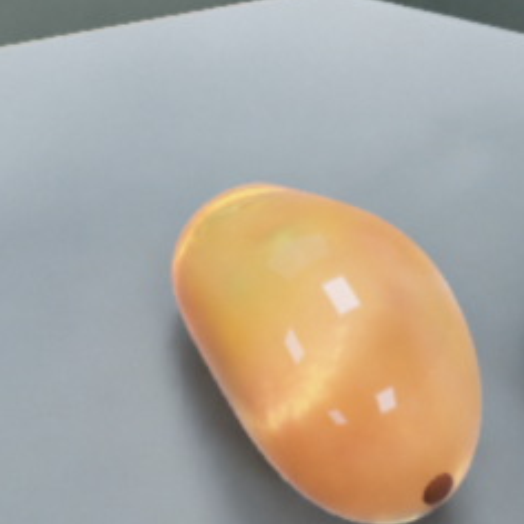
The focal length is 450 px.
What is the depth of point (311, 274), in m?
0.100
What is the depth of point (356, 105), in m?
0.312
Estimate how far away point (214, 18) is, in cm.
57.5
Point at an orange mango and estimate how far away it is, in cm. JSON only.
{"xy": [400, 380], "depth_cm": 8.4}
